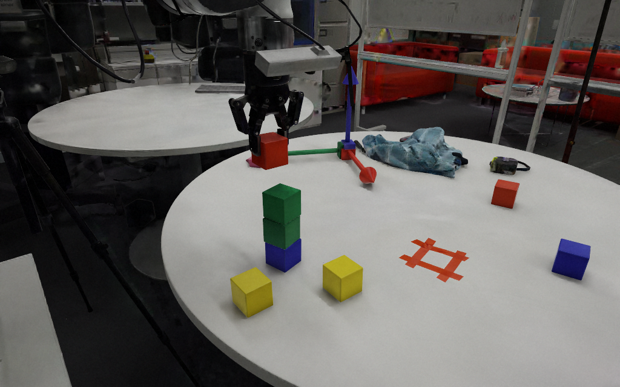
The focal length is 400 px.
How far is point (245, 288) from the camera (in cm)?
62.8
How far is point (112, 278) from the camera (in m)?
1.897
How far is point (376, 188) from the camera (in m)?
1.075
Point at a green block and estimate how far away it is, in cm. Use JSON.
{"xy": [276, 204], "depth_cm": 69.4}
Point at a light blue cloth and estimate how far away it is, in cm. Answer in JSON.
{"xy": [422, 157], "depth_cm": 120.1}
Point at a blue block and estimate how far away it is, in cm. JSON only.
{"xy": [574, 263], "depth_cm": 72.2}
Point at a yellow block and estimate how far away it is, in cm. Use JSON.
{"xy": [247, 285], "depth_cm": 63.4}
